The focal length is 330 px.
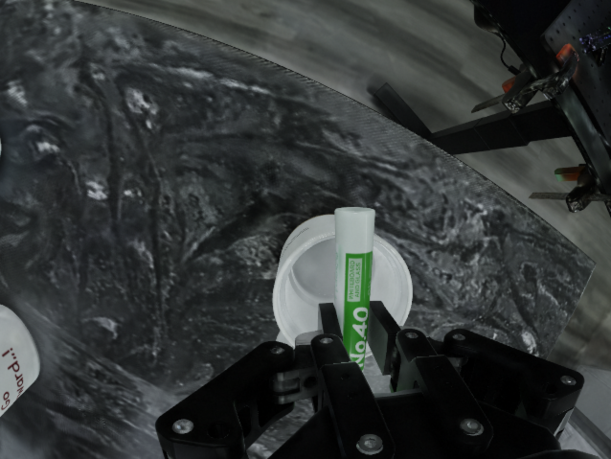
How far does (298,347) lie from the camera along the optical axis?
0.410 ft

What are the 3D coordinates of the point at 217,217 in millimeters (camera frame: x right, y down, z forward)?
(-81, -11, 302)

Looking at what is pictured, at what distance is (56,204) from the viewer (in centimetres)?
29.5

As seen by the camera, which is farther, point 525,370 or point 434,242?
point 434,242

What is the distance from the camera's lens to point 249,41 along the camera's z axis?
3.837ft

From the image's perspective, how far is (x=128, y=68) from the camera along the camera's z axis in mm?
276

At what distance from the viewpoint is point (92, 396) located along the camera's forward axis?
13.18 inches

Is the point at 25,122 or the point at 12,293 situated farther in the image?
the point at 12,293

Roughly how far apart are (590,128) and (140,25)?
24.01 inches

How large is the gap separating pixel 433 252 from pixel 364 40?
1170mm

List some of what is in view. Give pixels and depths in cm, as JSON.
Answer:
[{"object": "green pen", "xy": [350, 322], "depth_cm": 15.0}]

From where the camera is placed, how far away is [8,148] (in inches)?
11.11

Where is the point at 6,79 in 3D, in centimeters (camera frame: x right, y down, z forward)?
(-37.5, -19.0, 26.7)

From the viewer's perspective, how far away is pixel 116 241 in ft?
0.996

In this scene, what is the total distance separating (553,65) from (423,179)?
309 mm

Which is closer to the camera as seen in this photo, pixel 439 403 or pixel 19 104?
pixel 439 403

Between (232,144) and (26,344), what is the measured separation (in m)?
0.371

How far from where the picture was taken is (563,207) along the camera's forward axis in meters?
1.303
